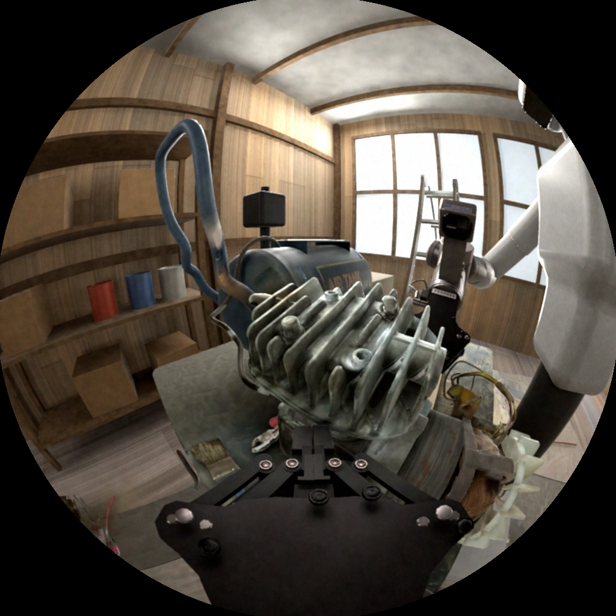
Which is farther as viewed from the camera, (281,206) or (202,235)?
(202,235)

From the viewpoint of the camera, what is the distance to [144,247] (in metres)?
1.120

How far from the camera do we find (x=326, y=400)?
0.331 feet

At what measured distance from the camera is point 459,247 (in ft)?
0.719

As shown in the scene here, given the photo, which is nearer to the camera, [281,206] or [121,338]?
[281,206]

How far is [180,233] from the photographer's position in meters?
0.338

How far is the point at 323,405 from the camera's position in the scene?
0.099m

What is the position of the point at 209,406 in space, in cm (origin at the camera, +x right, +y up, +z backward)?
(-19.7, -19.8, -36.8)

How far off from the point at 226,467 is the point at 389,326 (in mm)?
296

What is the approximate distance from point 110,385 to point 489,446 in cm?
142.2

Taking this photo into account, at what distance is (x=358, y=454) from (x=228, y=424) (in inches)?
13.54

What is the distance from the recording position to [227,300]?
336mm

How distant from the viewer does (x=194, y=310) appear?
1.541 meters

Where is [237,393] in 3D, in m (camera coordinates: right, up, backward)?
(-0.149, -0.182, -0.416)

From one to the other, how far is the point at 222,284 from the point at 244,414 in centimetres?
25.2

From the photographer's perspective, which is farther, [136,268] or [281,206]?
[136,268]

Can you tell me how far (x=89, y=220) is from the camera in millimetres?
750
